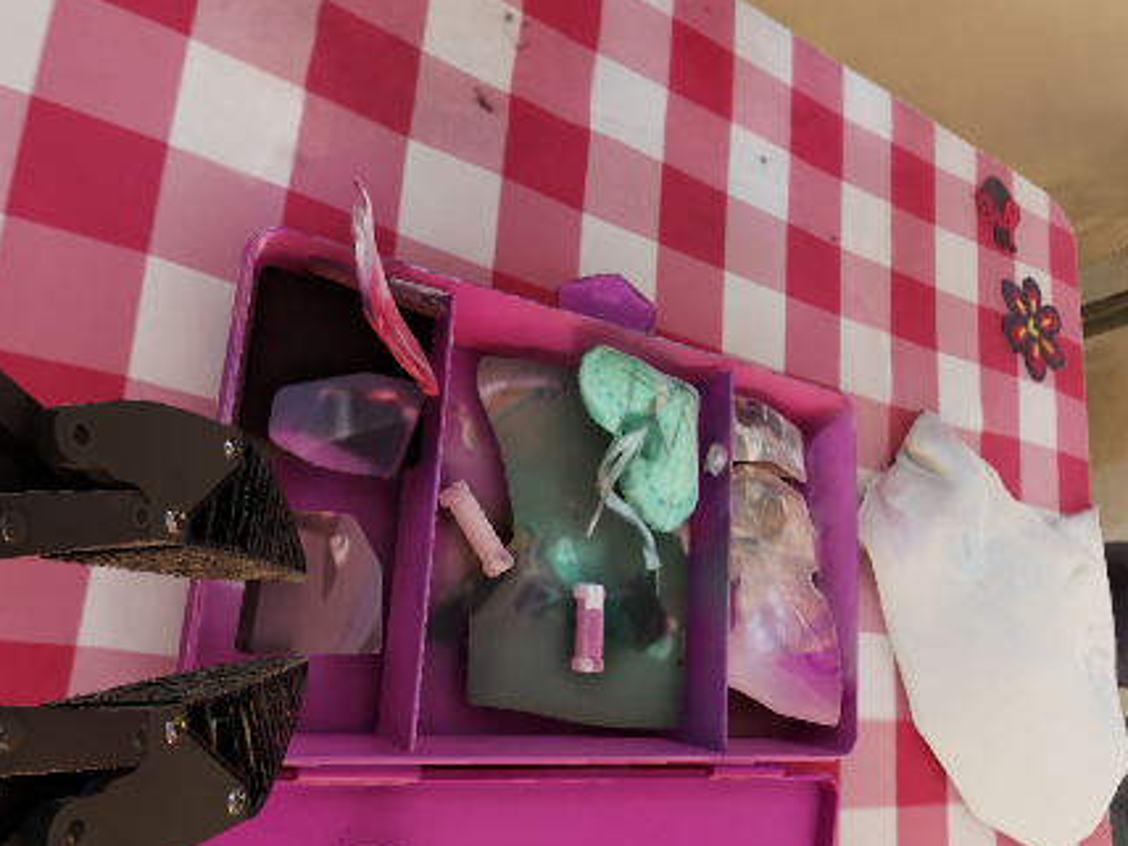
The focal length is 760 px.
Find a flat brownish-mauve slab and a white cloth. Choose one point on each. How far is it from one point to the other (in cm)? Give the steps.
Flat brownish-mauve slab: pixel (336, 573), depth ≈ 21.4 cm
White cloth: pixel (984, 583), depth ≈ 43.6 cm
Offset in the image plane ≈ 31.4 cm
Depth offset = 43.6 − 21.4 = 22.2 cm
Distance = √(offset in the image plane² + depth offset²) = √(31.4² + 22.2²) = 38.5 cm
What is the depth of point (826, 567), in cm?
36.9
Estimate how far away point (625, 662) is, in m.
0.32
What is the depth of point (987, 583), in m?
0.44
